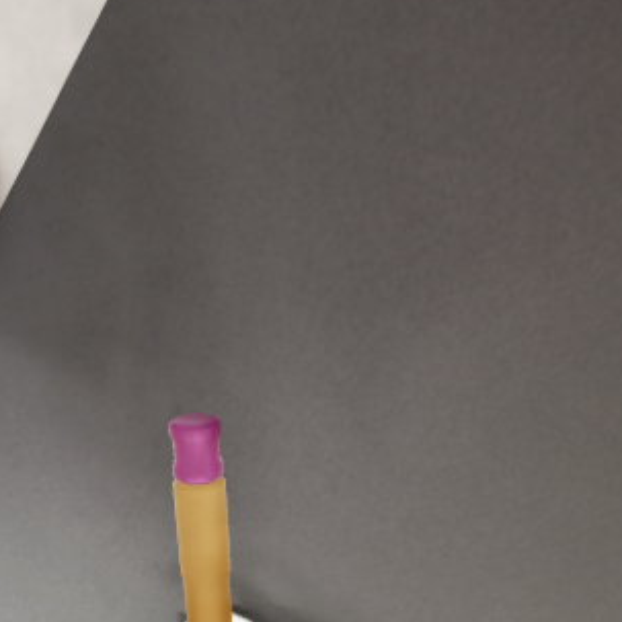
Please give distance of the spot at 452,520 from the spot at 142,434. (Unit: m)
Approximately 0.081 m
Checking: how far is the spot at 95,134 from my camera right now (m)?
Approximately 0.111 m
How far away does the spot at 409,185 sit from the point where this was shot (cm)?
Approximately 12.5 cm
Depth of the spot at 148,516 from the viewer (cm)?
Approximately 11.8 cm
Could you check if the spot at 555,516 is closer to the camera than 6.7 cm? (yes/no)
No
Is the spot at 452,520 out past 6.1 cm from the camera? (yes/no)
Yes
